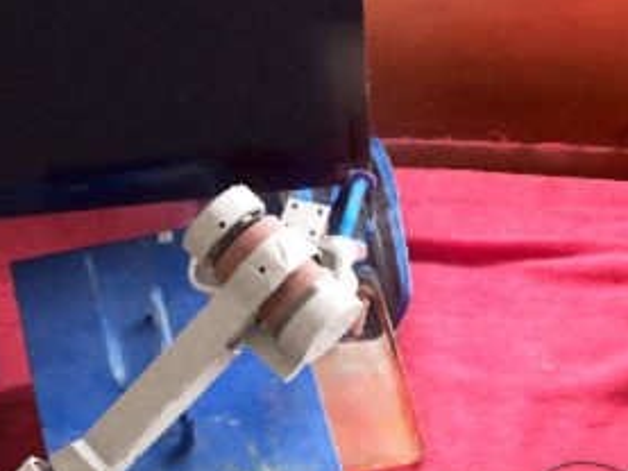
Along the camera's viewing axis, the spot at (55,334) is 1.72 metres out.
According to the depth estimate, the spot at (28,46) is 1.78 metres from the camera.
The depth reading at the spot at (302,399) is 1.68 metres.
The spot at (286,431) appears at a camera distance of 1.66 metres.
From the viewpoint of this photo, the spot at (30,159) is 1.85 metres away.
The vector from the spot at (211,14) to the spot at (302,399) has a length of 0.29 metres.
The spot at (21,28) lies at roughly 1.77 metres from the camera.
